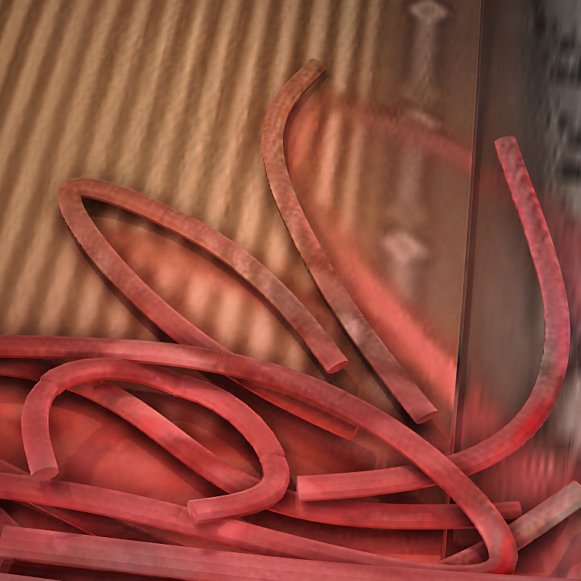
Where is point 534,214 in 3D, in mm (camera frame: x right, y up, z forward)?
(69, 21, 412)

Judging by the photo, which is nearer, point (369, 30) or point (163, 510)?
point (163, 510)

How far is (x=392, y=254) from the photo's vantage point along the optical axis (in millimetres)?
430

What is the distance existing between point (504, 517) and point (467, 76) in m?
0.160

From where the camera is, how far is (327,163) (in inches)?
17.66

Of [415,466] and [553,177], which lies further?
[553,177]

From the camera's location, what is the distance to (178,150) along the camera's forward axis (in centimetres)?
45.0

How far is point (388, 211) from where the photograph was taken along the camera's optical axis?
1.440 ft

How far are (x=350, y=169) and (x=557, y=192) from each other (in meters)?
0.064

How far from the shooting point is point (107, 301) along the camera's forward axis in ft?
1.368

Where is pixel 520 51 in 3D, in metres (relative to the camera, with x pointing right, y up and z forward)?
(0.076, 0.079, 0.483)

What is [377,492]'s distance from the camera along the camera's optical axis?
0.370 meters

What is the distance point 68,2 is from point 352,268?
0.141m

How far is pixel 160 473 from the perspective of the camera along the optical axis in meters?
0.385

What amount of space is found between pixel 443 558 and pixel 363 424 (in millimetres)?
39

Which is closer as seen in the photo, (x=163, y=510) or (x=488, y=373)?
(x=163, y=510)

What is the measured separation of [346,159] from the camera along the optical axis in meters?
0.450

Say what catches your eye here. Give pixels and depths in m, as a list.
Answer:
- red cords (134,203): 0.432 m
